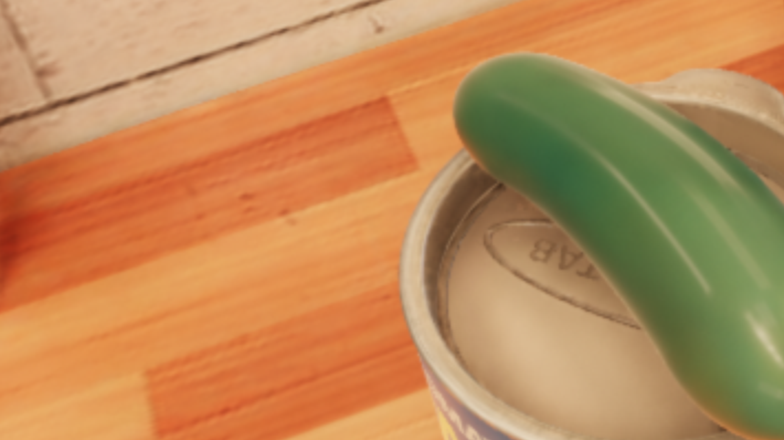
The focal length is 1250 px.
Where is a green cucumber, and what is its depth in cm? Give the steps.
Location: (641, 220)
Endpoints: (611, 287), (746, 165)
Span in the image = √((746 − 611)² + (287 − 165)²) = 182 px
True span ≈ 2.1 cm
Depth = focal length × true span ÷ span in the image = 1250 × 2.1 ÷ 182 = 14.4 cm
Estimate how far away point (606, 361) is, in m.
0.163
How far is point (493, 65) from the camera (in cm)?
17.1
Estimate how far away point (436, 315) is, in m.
0.173
